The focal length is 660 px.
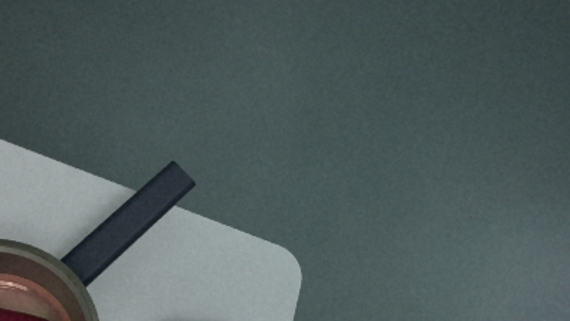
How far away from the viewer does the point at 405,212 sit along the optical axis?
1.67m

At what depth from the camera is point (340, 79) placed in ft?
5.72

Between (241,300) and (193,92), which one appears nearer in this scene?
(241,300)

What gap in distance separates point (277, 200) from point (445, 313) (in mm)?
501

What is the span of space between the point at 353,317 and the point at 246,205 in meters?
0.36

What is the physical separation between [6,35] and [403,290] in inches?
42.31

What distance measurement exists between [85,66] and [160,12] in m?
0.24

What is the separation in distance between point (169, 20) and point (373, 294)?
2.681 feet

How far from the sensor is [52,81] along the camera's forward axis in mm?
1452

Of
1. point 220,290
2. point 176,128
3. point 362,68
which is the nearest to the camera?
point 220,290

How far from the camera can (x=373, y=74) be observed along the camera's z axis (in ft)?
5.87

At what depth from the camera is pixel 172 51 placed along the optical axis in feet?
5.21

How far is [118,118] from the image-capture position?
1.48 metres

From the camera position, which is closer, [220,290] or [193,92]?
[220,290]

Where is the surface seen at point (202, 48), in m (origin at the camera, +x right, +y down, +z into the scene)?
(-0.201, -0.271, 1.623)

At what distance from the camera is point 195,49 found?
1.61 meters

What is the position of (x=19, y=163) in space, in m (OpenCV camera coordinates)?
(-0.248, 0.003, 0.618)

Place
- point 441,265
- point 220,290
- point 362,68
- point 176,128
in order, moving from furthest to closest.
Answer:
point 362,68 → point 441,265 → point 176,128 → point 220,290

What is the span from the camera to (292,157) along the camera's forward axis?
5.269 ft

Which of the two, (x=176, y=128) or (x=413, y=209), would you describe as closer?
(x=176, y=128)

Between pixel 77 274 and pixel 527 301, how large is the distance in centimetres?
145.7

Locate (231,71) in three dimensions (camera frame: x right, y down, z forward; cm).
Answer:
(-13.2, -21.7, 162.9)

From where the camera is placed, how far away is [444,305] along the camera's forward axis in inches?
63.49
